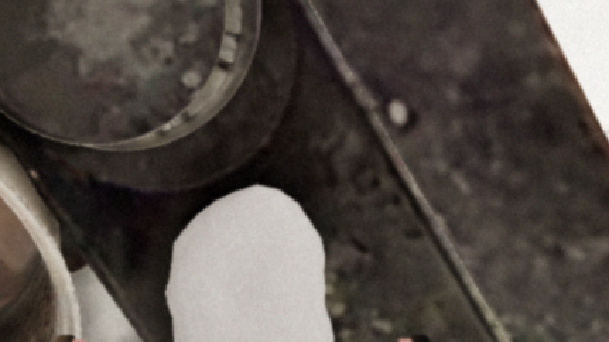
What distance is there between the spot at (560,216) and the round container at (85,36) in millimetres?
131
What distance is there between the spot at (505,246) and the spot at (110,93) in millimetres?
111
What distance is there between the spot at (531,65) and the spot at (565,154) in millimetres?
25
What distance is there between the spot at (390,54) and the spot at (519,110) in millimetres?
36
